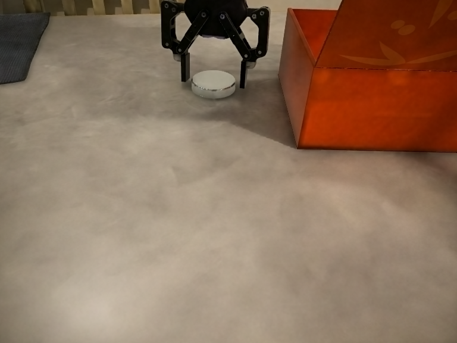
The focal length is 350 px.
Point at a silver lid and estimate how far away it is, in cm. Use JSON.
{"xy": [214, 81], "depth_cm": 49.4}
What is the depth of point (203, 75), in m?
0.507
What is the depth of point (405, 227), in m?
0.318
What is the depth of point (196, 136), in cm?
41.5
